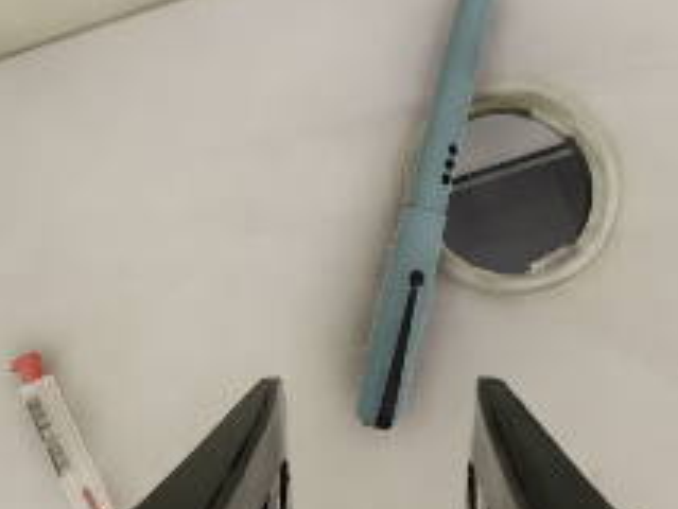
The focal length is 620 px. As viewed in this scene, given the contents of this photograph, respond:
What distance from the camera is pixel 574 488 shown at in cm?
6.6

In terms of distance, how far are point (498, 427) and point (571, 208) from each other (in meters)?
0.89

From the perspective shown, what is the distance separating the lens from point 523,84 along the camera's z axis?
19.2cm

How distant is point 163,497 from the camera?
6.8 cm

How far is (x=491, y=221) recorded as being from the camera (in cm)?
92.4

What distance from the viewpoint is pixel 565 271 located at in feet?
0.62

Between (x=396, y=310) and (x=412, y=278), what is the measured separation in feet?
0.04

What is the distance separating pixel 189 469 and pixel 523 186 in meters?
0.91

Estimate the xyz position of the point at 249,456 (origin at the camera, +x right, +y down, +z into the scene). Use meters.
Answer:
(-0.010, 0.023, 0.076)

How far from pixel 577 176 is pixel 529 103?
774mm

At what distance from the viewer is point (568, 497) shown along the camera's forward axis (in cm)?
6.5

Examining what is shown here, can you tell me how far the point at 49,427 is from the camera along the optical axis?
8.17 inches

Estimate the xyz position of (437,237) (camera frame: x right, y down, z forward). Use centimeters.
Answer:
(3.0, -0.6, 18.3)

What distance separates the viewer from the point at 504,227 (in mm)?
921

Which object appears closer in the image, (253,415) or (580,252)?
(253,415)
